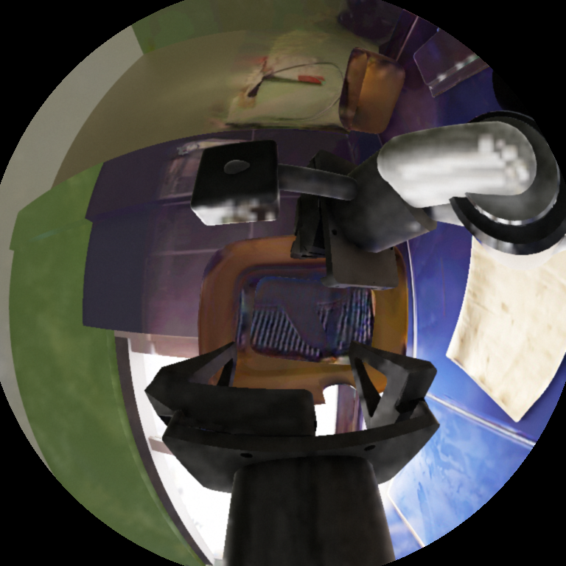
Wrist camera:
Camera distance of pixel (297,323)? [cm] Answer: 23.7 cm.
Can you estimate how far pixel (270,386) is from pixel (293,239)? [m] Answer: 0.153 m.
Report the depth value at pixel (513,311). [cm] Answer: 10.9 cm.
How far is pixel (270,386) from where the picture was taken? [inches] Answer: 7.9 in.
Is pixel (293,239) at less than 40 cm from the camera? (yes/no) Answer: Yes.
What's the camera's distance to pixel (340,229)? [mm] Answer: 120 mm.
